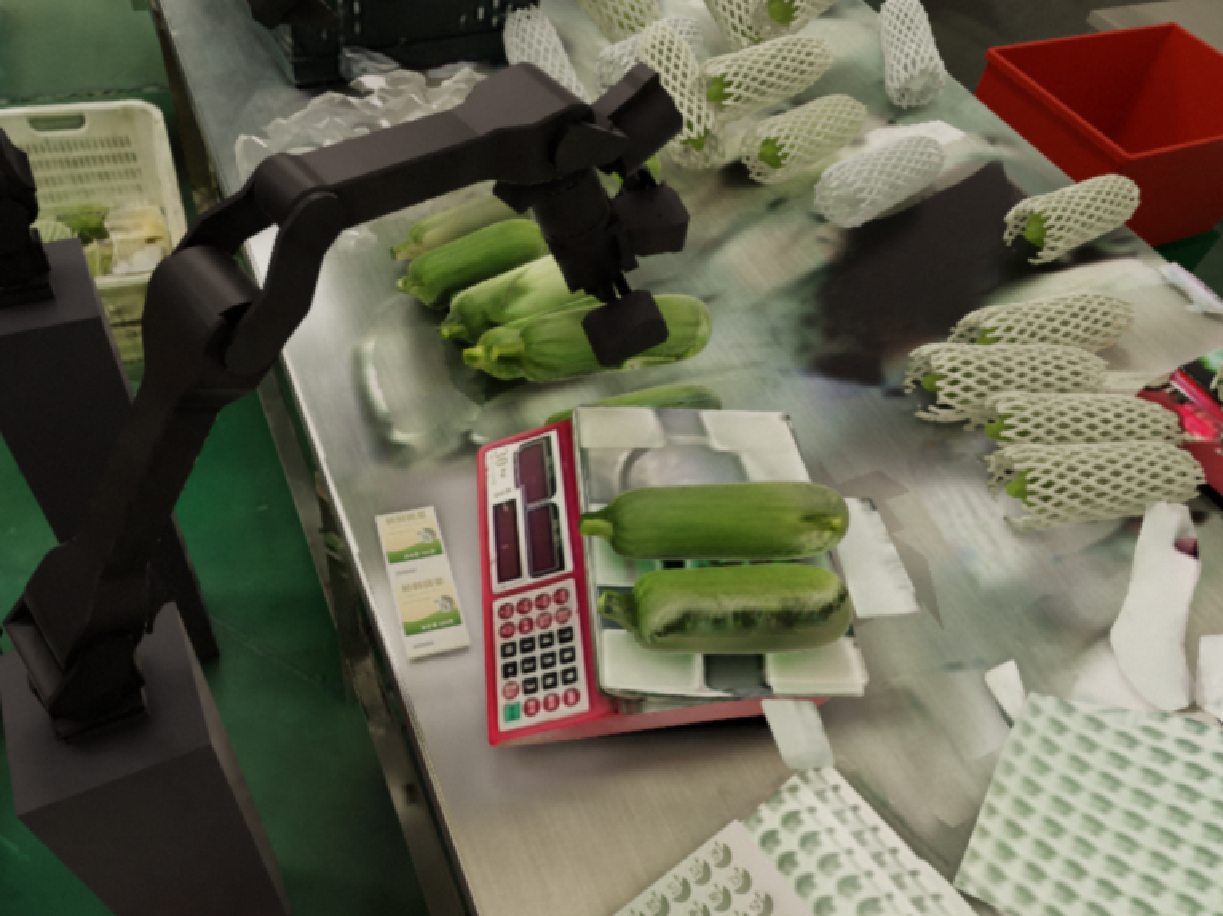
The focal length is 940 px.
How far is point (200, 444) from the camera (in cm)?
60.9
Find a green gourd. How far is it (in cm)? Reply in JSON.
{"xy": [811, 616], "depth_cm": 70.5}
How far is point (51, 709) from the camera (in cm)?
65.3
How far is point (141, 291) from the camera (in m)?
1.817
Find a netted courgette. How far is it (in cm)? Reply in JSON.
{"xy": [1131, 473], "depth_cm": 98.1}
